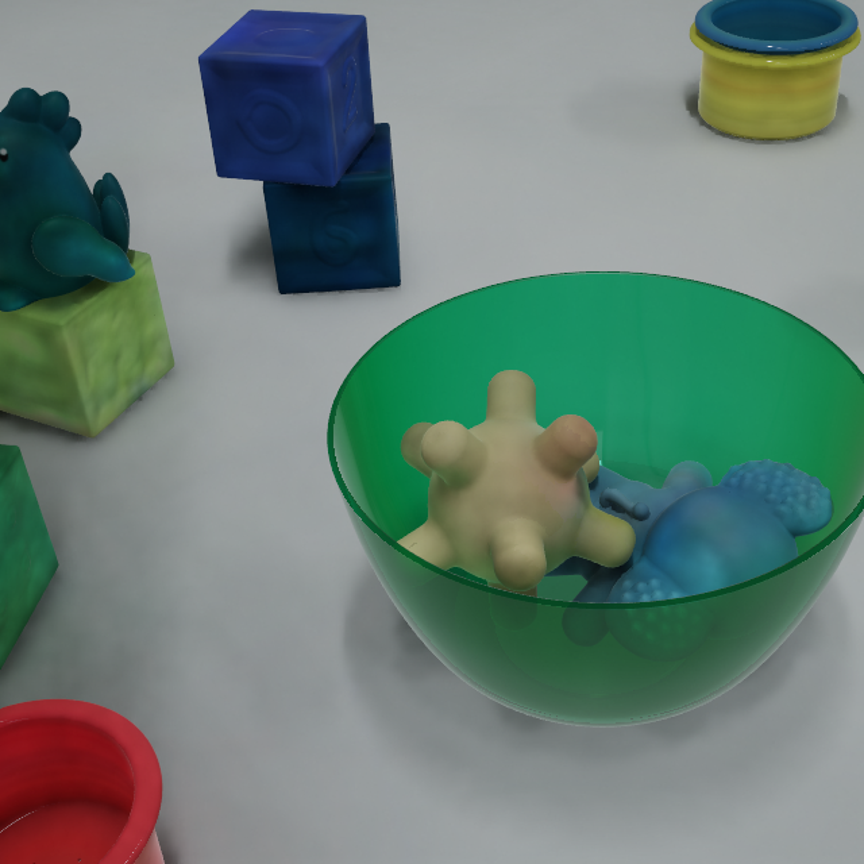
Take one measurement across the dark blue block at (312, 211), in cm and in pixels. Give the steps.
True span ≈ 5.5 cm
Endpoints: (267, 215), (396, 204)
Span in the image = sqrt((396 - 267)^2 + (215 - 204)^2) = 129 px
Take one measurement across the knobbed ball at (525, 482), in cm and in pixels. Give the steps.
True span ≈ 5.4 cm
Endpoints: (426, 520), (596, 455)
Span in the image = sqrt((596 - 426)^2 + (520 - 455)^2) = 182 px
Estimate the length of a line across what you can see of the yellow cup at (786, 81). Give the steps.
True span ≈ 6.9 cm
Endpoints: (700, 80), (839, 83)
Span in the image = sqrt((839 - 700)^2 + (83 - 80)^2) = 139 px
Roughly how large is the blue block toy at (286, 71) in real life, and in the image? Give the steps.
True span ≈ 7.5 cm
Endpoints: (286, 10), (286, 183)
Span in the image = 183 - 10 = 173 px
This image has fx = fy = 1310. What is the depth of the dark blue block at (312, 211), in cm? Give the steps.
Depth = focal length * true span / span in the image = 1310 * 5.5 / 129 = 55.9 cm
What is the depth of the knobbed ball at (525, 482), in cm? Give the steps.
Depth = focal length * true span / span in the image = 1310 * 5.4 / 182 = 38.9 cm
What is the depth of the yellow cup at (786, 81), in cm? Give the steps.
Depth = focal length * true span / span in the image = 1310 * 6.9 / 139 = 65.0 cm
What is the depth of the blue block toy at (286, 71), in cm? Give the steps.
Depth = focal length * true span / span in the image = 1310 * 7.5 / 173 = 56.8 cm
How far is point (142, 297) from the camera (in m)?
0.510
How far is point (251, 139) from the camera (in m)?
0.539
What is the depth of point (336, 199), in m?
0.553
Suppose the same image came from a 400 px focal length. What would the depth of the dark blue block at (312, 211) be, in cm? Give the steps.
Depth = focal length * true span / span in the image = 400 * 5.5 / 129 = 17.1 cm
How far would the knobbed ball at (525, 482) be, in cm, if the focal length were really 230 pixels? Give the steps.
Depth = focal length * true span / span in the image = 230 * 5.4 / 182 = 6.8 cm
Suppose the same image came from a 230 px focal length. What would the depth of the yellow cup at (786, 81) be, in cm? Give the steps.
Depth = focal length * true span / span in the image = 230 * 6.9 / 139 = 11.4 cm
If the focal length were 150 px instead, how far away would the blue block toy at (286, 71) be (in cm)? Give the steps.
Depth = focal length * true span / span in the image = 150 * 7.5 / 173 = 6.5 cm
